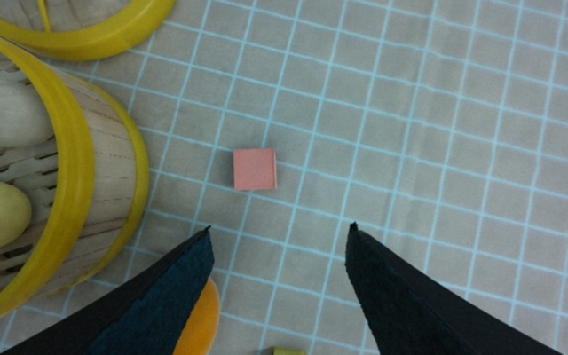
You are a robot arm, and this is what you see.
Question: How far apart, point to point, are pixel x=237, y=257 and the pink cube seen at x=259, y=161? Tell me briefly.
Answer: About 0.101 m apart.

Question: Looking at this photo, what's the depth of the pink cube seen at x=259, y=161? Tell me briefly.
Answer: It's about 0.139 m away.

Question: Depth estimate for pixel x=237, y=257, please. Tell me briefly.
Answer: Depth: 0.169 m.

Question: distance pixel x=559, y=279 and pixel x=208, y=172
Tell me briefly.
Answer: Estimated: 0.375 m.

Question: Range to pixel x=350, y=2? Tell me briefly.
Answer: Depth: 0.185 m.

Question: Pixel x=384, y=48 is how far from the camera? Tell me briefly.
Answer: Roughly 0.183 m from the viewpoint.

